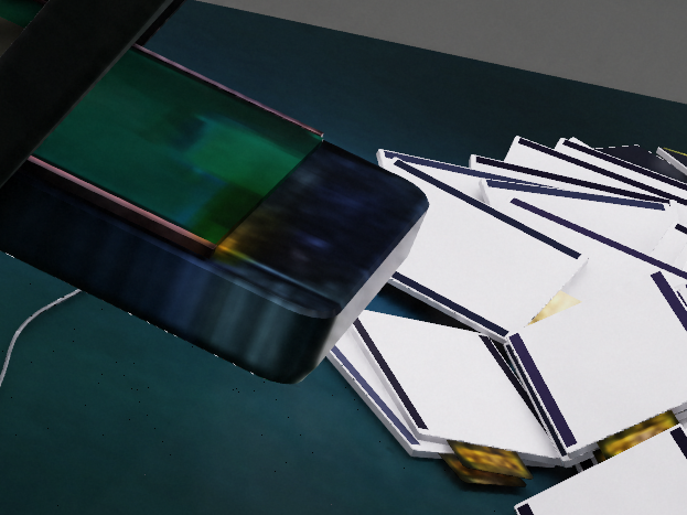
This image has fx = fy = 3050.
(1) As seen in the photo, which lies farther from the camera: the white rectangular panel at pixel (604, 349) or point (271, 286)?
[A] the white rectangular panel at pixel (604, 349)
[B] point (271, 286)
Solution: A
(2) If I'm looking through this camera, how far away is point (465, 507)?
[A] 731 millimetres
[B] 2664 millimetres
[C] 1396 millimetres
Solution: A
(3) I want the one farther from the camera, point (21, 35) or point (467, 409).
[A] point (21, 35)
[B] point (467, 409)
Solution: B
